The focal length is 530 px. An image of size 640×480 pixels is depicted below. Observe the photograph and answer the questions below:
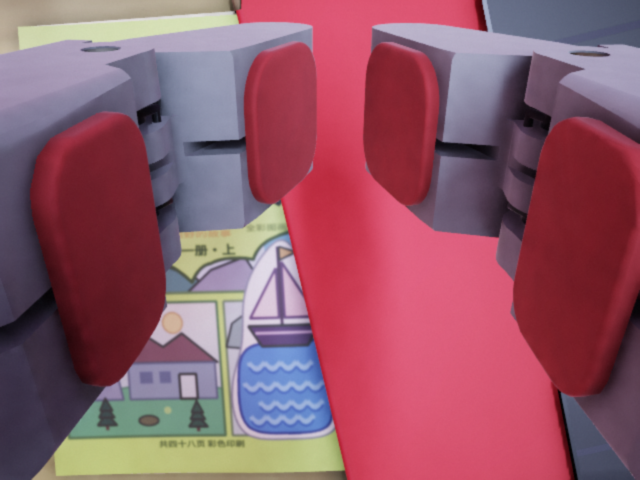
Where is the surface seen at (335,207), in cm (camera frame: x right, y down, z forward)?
(0.7, -1.4, 23.4)

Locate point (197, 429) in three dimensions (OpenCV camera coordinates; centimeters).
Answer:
(-5.8, 9.0, 25.2)

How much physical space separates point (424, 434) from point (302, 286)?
0.088 metres

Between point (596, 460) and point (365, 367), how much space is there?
0.363 feet

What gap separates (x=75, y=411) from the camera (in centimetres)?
6.1

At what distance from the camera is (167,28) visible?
0.234 m

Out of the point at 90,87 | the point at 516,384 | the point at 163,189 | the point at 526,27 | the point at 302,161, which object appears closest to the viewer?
the point at 90,87

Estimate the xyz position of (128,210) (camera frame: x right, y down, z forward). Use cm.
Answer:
(-2.3, -0.4, 6.4)

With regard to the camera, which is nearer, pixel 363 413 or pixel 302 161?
pixel 302 161

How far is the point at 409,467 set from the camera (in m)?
0.245

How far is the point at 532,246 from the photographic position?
70mm

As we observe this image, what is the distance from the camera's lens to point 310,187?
233 millimetres

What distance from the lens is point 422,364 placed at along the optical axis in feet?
0.789

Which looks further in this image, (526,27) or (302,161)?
(526,27)

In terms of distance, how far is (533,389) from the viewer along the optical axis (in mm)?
242

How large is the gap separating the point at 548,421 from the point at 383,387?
77 mm

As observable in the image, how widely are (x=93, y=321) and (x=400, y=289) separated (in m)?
0.190

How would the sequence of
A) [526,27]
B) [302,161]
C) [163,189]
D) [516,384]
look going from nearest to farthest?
[163,189] < [302,161] < [526,27] < [516,384]

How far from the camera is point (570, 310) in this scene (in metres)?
0.061

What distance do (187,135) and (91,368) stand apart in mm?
50

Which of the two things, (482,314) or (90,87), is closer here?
(90,87)

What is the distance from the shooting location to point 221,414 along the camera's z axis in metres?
0.250

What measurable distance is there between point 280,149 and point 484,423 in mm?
187
